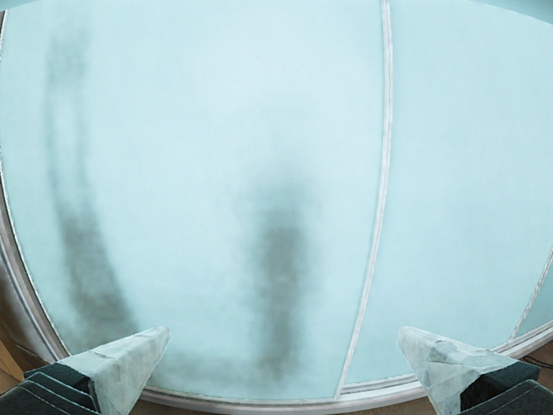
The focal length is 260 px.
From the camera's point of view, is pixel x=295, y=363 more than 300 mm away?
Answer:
yes
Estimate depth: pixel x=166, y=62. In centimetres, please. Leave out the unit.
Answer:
30.5
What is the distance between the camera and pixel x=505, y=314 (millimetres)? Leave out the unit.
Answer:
524
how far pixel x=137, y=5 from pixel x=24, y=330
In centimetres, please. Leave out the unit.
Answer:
92.8
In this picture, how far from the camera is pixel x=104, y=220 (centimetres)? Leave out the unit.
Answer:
37.9
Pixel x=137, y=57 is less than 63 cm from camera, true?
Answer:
yes
